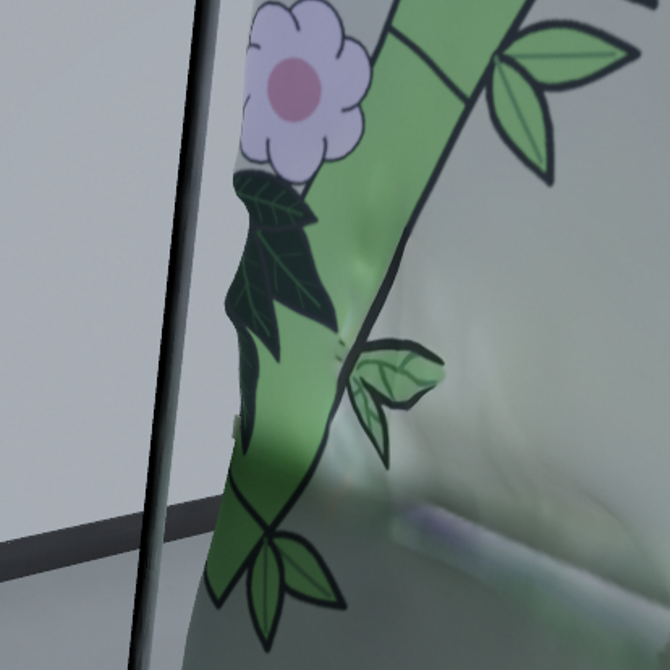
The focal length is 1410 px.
depth of the spot at pixel (x=104, y=555)
Answer: 2.85 meters
Range to the spot at pixel (x=130, y=563)?
Answer: 2.84 meters
Please tell me the depth of the spot at pixel (x=109, y=557) as seen from the camera.
Answer: 2.86 meters
Relative to the camera, is the spot at pixel (x=188, y=133) farther off than the spot at pixel (x=54, y=541)?
Answer: No
